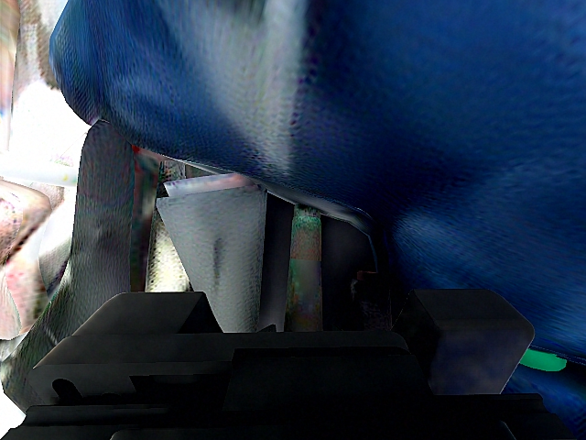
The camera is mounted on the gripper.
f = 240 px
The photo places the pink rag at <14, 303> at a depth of 18.7 cm.
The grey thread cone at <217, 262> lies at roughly 13.0 cm from the camera.
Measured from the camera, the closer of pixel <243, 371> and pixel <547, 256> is pixel <243, 371>.
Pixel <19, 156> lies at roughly 15.9 cm from the camera.
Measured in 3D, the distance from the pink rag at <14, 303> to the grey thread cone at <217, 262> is 17.6 cm.
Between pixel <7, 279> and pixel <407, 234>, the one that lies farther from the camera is pixel <7, 279>.
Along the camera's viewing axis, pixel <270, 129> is 9.2 cm out.
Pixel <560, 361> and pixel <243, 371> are 11.8 cm apart.
